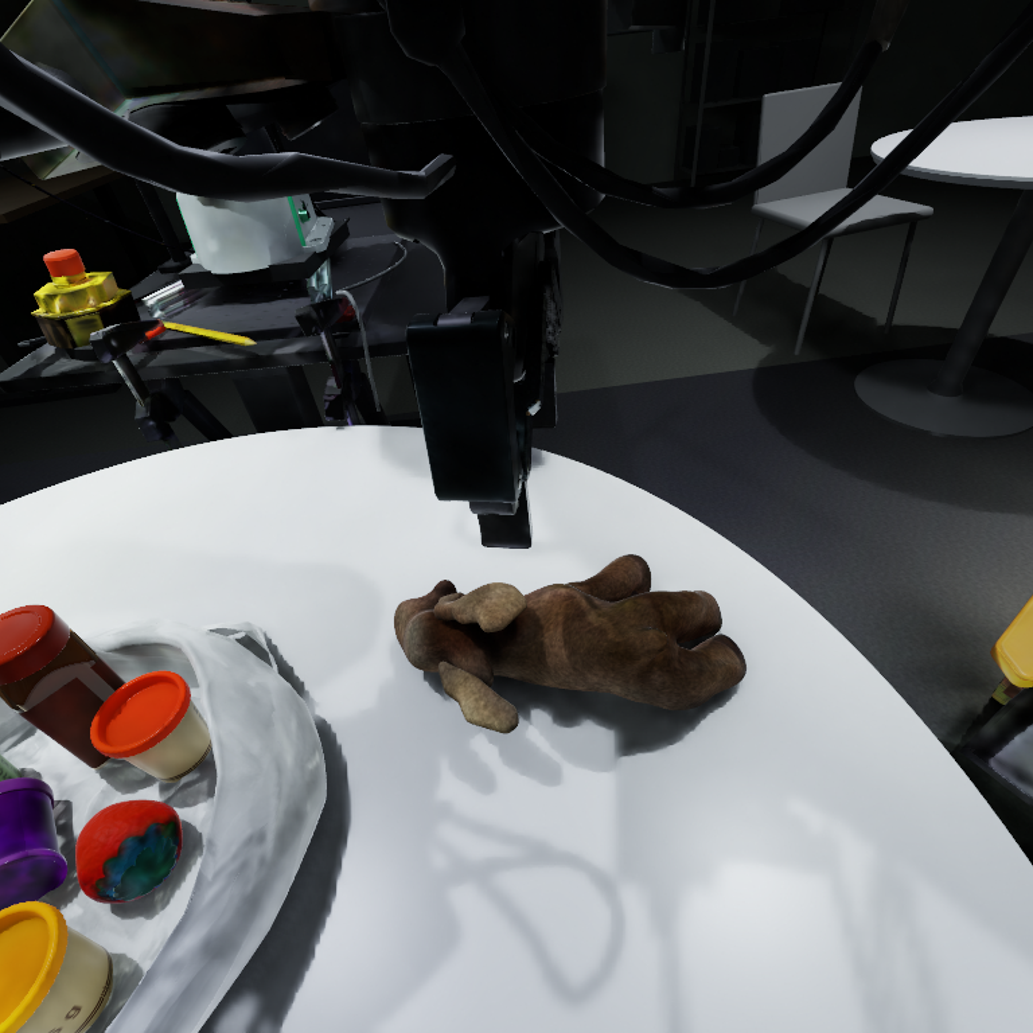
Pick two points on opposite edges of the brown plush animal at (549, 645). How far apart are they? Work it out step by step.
Actual size: about 19.9 cm
Edges: (411, 664), (722, 623)
Size in the image = sqrt((722 - 411)^2 + (664 - 623)^2) = 314 px
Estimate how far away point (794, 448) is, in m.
1.692
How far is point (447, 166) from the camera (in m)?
0.132
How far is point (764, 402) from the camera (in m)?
1.898
